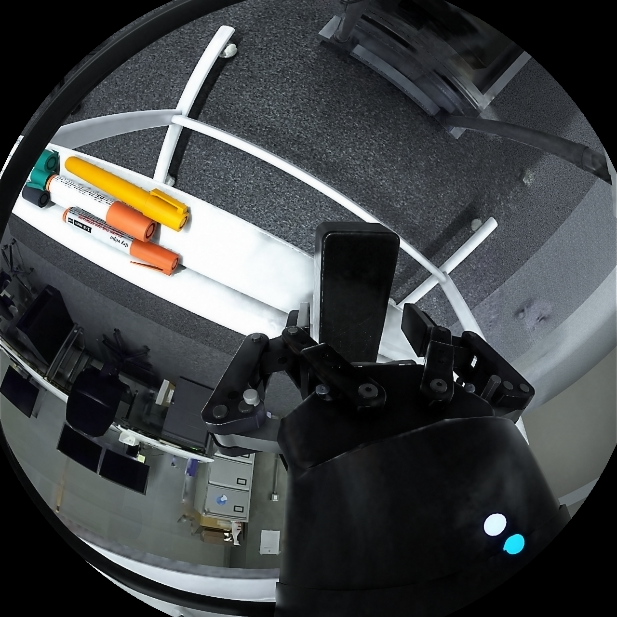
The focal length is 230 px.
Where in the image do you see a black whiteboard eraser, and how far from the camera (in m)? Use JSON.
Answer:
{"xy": [371, 262], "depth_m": 0.138}

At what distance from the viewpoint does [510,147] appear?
563 millimetres

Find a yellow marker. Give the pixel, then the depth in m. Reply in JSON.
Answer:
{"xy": [100, 177], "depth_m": 0.102}

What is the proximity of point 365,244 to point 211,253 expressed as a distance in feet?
0.381

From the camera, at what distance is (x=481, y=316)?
4.271 ft

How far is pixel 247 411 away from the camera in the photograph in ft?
0.228

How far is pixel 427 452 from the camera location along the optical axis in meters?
0.032

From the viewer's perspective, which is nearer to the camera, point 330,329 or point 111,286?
point 330,329

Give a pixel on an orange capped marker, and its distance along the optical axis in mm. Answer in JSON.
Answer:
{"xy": [90, 203], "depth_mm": 111}

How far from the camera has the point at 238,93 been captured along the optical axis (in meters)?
0.551

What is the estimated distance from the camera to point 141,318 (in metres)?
1.430

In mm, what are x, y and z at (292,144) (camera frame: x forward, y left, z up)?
(707, 58, 606)

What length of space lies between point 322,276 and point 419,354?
77 millimetres

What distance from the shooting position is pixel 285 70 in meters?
0.496

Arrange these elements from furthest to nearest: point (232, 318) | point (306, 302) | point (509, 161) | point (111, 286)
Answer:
point (111, 286), point (509, 161), point (232, 318), point (306, 302)

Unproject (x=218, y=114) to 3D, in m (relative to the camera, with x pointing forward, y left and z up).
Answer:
(0.603, 0.335, 0.724)

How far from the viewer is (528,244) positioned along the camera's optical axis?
880mm

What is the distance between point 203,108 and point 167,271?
2.886 feet

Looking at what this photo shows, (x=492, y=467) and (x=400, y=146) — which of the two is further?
(x=400, y=146)

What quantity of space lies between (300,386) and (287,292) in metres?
0.100
